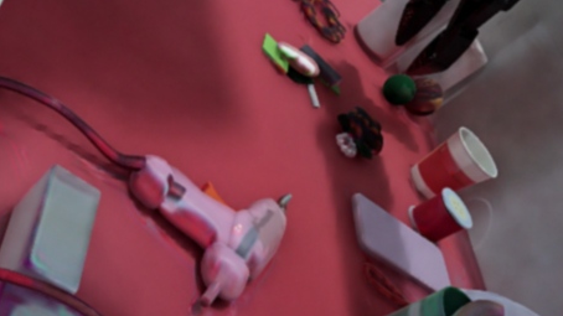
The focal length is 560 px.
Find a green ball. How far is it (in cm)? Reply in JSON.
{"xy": [393, 92], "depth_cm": 79.0}
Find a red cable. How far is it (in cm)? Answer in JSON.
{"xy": [79, 306], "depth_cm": 21.8}
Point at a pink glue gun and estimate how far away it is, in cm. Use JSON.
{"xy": [228, 241], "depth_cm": 38.5}
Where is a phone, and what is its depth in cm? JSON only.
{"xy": [388, 231], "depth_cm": 57.5}
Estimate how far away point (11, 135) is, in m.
0.335
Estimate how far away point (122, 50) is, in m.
0.453
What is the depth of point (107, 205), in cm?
35.6
